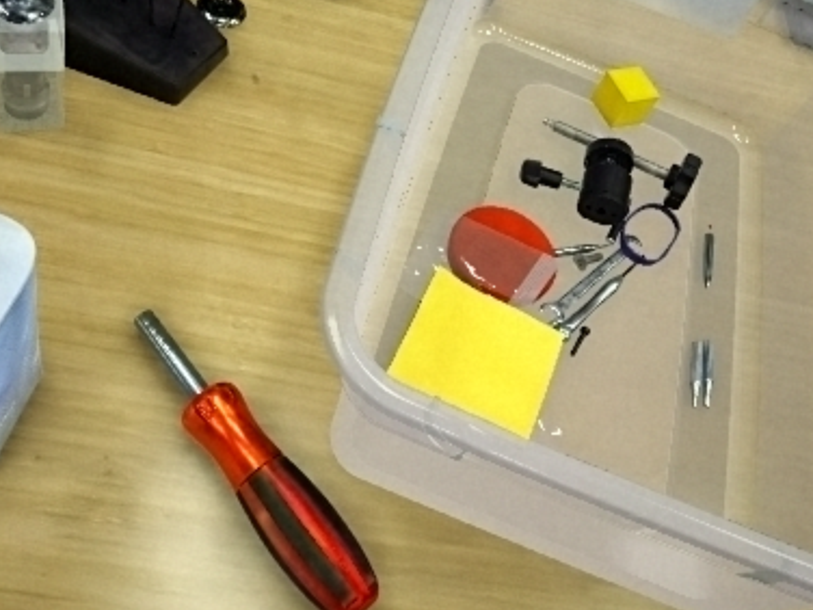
Out of the small clear container at (11, 40) and the red screwdriver at (290, 537), which is closer in?
Answer:
the red screwdriver
check: width of the small yellow block < 6 centimetres?
Answer:
yes
